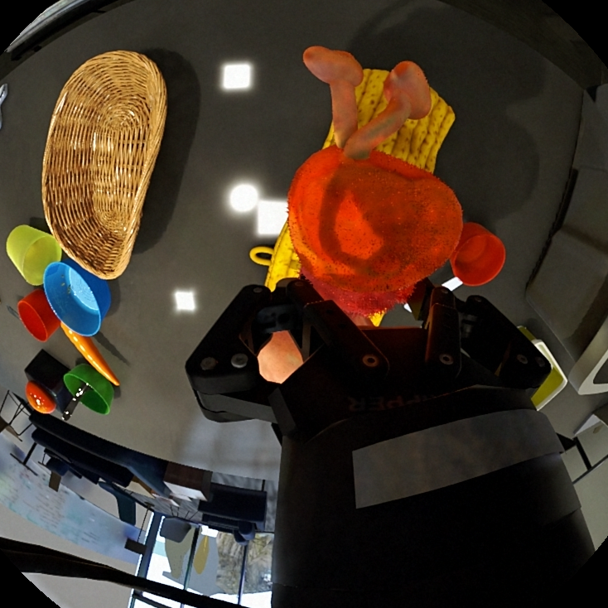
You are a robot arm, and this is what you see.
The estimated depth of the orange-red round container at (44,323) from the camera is 29.4 centimetres.
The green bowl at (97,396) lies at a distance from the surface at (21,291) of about 28.0 centimetres.
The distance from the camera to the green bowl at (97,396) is 43.6 centimetres.
